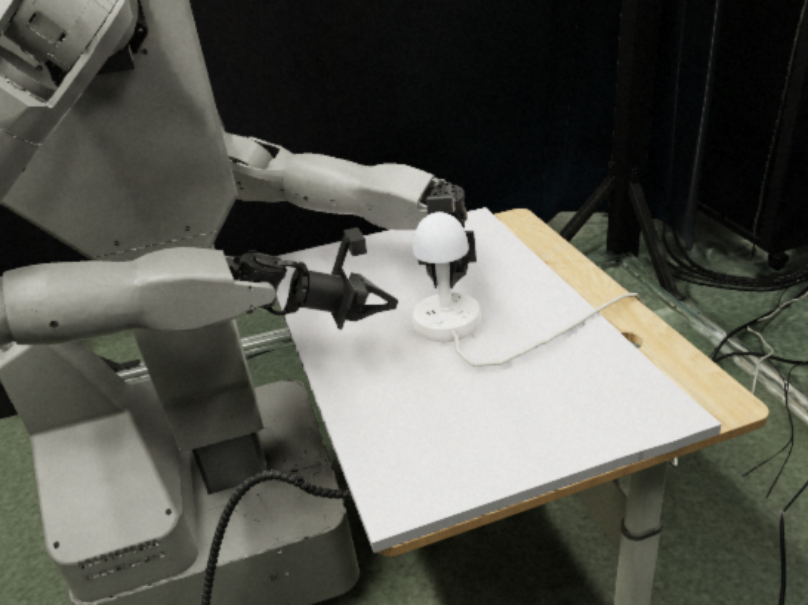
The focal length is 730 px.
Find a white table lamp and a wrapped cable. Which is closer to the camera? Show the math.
White table lamp: pixel (431, 324), depth ≈ 119.2 cm
Wrapped cable: pixel (249, 482), depth ≈ 106.1 cm
Comparison: 106.1 < 119.2
Closer to the camera: wrapped cable
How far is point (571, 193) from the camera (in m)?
2.56
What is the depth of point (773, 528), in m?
1.57
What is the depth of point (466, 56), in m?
2.14
